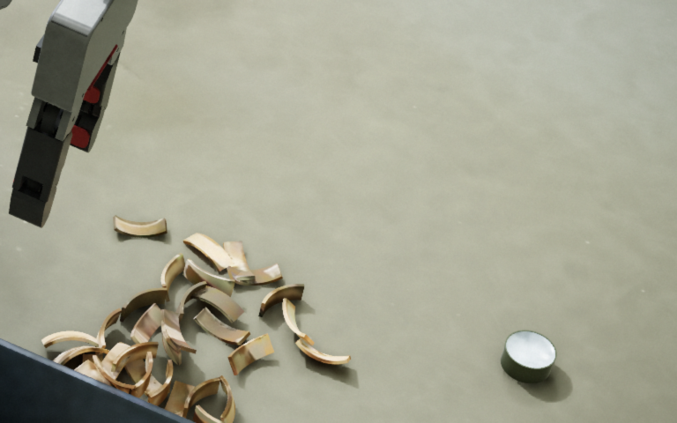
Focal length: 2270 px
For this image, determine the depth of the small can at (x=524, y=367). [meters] 2.61
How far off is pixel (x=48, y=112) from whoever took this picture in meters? 2.31
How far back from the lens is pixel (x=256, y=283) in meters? 2.66
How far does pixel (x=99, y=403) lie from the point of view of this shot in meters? 2.37
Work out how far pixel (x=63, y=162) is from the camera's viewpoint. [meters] 2.37
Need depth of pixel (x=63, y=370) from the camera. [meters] 2.38
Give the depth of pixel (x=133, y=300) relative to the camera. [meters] 2.58
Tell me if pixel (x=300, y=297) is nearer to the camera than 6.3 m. yes
